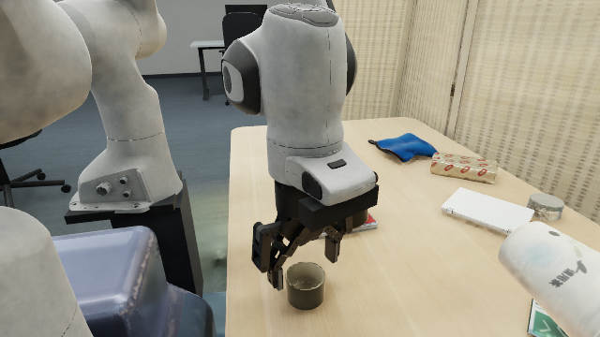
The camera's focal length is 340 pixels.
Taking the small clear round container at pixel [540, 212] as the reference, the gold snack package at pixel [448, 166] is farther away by 171 mm.
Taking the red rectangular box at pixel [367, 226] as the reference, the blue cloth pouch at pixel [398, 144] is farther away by 341 mm.
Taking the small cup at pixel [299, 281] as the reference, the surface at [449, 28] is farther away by 599 mm.
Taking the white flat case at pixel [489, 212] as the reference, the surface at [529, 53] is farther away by 244 mm.
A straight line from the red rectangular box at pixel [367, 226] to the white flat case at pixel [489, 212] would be 243 mm long.
